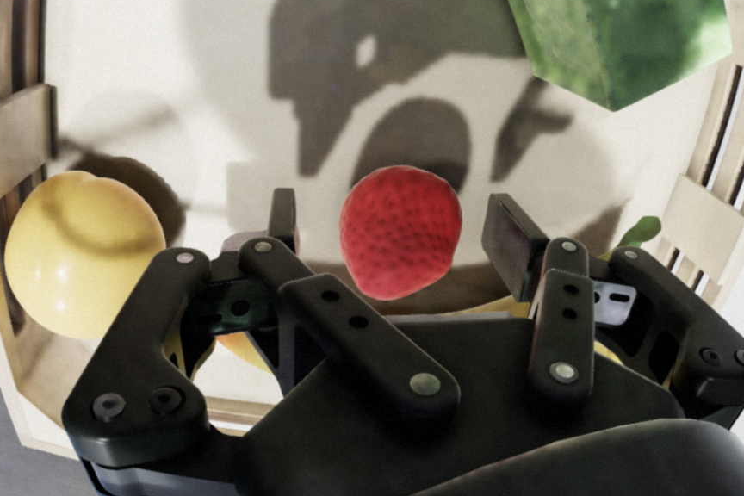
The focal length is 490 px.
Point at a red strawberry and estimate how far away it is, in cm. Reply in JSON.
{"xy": [388, 248], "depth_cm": 14.4}
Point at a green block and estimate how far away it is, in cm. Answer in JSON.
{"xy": [623, 0], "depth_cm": 10.5}
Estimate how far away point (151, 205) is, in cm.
18.6
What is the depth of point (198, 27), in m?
0.160
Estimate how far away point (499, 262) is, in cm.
15.0
